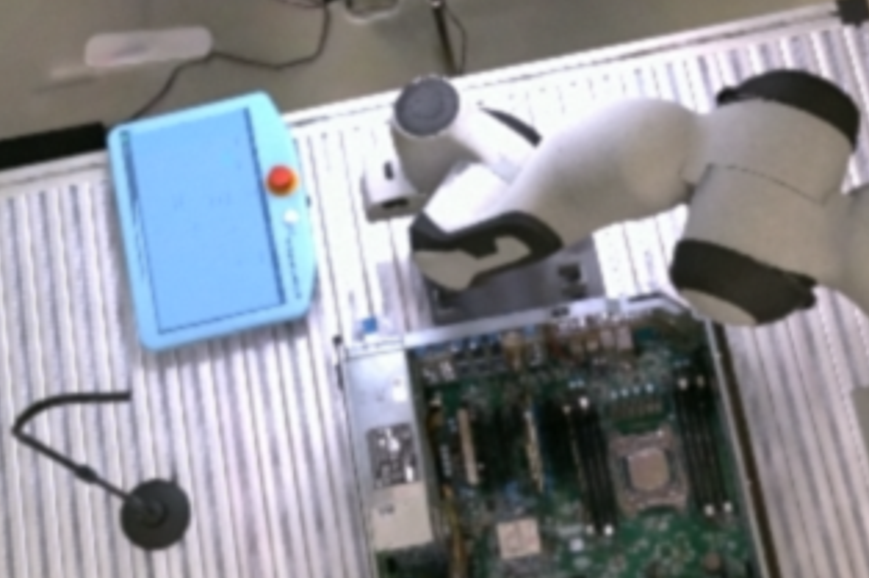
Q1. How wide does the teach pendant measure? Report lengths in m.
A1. I'd say 0.23 m.

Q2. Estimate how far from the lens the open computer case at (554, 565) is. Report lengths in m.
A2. It's about 1.70 m away.

